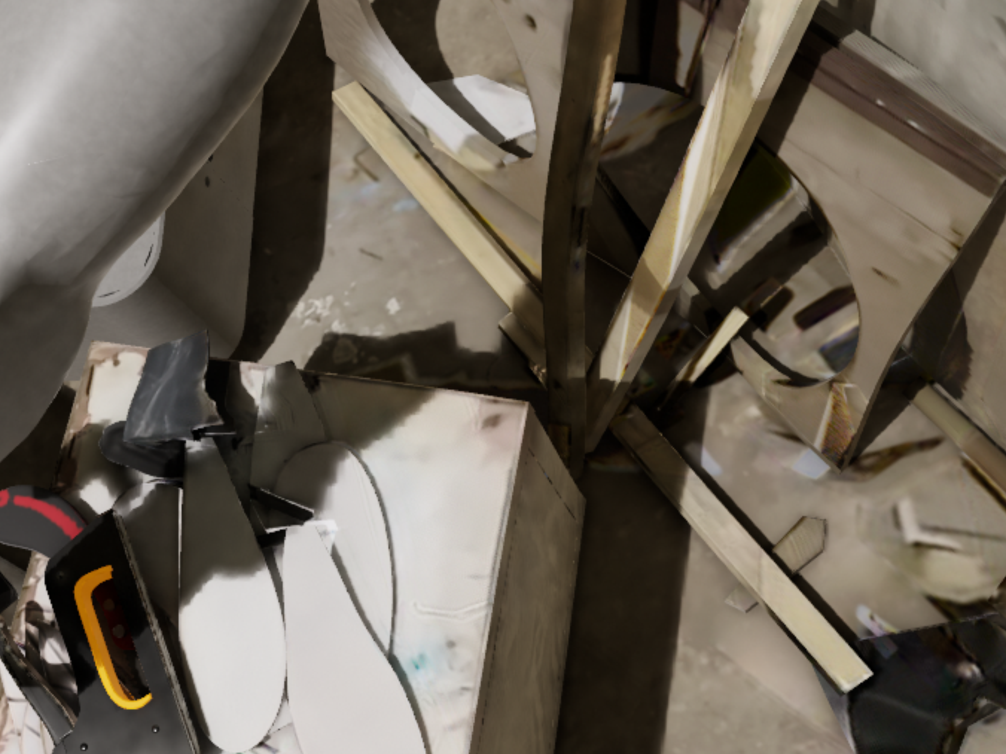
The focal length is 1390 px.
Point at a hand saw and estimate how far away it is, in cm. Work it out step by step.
Location: (46, 525)
Edge pixels: (20, 547), (49, 490)
Size in the image = √((49 - 20)² + (547 - 490)²) = 64 px
Real size ≈ 4.1 cm
Depth = focal length × real size / size in the image = 1390 × 4.1 / 64 = 89.0 cm
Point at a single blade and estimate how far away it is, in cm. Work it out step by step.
Location: (372, 730)
Edge pixels: (288, 707), (391, 666)
Size in the image = √((391 - 288)² + (707 - 666)²) = 111 px
Real size ≈ 6.9 cm
Depth = focal length × real size / size in the image = 1390 × 6.9 / 111 = 86.4 cm
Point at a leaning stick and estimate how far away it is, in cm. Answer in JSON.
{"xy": [750, 82], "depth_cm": 82.2}
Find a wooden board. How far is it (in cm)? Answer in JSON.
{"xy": [923, 149], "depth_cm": 82.2}
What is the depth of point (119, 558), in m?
0.878
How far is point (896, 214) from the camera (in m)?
0.870
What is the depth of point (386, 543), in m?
0.872
